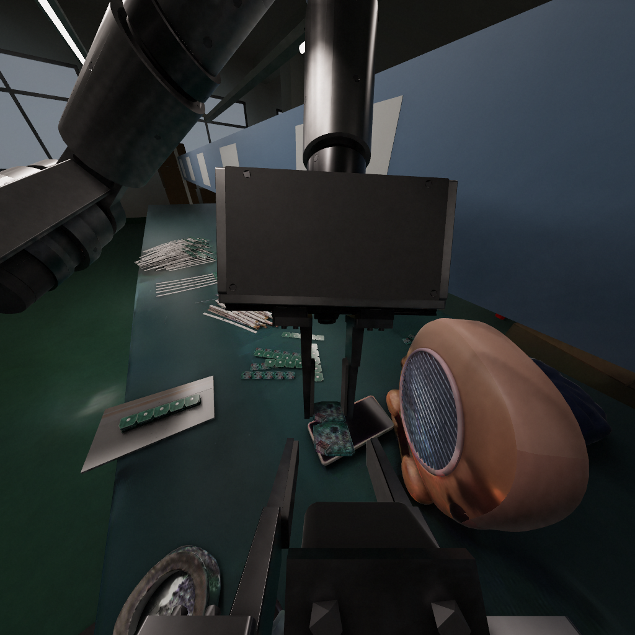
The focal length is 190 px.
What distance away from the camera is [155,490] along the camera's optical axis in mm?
334

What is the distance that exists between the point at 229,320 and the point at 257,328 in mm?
122

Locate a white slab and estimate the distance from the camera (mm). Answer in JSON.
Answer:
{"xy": [107, 438], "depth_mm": 388}

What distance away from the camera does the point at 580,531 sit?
31.5 cm

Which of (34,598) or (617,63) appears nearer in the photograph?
(617,63)

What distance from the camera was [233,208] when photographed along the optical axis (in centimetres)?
11.9

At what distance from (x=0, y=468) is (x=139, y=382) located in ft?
4.14

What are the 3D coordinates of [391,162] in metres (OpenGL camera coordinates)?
(0.113, 0.235, -0.295)

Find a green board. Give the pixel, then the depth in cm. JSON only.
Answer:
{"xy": [329, 444], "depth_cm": 11.5}

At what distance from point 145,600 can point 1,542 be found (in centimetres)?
124.4

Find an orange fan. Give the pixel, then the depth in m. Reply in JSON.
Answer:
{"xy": [479, 438], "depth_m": 0.218}

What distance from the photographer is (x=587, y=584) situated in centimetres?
27.3

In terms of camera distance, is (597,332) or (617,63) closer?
(617,63)

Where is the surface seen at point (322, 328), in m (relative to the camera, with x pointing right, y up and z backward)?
(0.017, -0.039, -0.705)

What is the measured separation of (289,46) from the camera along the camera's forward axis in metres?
1.00

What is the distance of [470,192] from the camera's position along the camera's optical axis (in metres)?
0.23

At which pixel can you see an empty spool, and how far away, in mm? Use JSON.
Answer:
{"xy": [177, 563], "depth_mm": 246}

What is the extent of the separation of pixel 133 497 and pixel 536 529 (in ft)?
2.18

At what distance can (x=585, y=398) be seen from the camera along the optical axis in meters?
0.44

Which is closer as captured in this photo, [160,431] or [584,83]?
[584,83]

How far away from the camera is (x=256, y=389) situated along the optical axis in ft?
1.63
